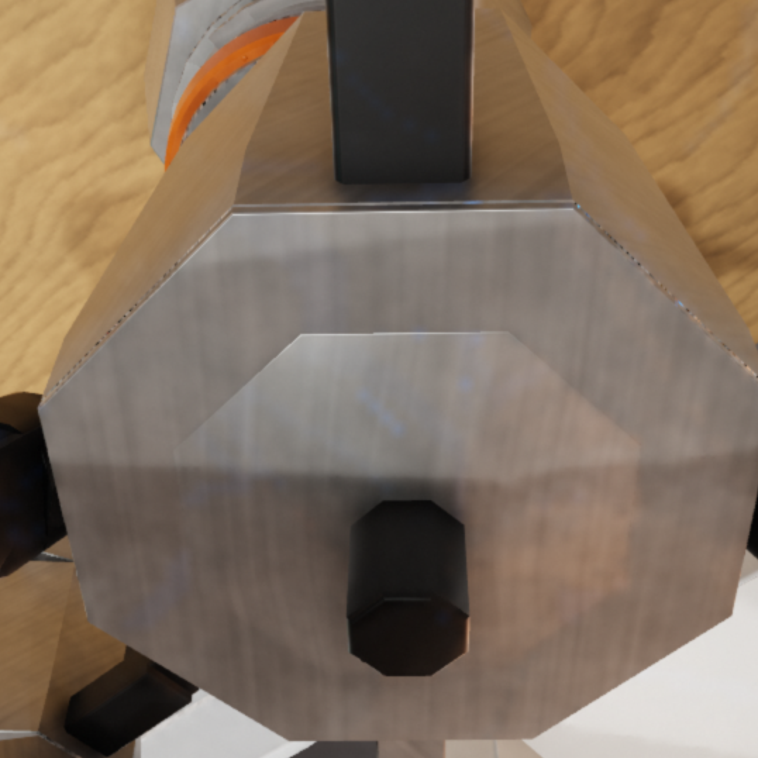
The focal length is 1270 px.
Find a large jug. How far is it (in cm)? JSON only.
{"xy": [495, 444], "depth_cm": 12.9}
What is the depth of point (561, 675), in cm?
15.3
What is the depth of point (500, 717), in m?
0.158
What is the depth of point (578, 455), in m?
0.131
